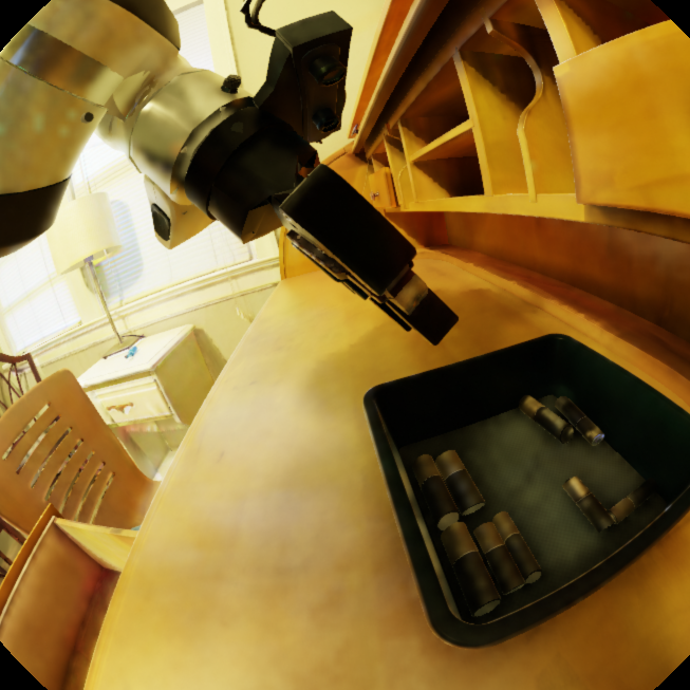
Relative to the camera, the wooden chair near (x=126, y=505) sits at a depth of 23.3 in.
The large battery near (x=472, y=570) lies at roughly 4.4 in from the camera.
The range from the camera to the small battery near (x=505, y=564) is 4.4 in.
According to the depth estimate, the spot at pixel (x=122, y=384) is 33.7 in from the camera.
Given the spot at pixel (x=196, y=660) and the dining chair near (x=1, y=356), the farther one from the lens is the dining chair near (x=1, y=356).
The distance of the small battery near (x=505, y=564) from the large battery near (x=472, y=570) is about 0.7 in.
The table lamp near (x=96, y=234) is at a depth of 32.3 in.
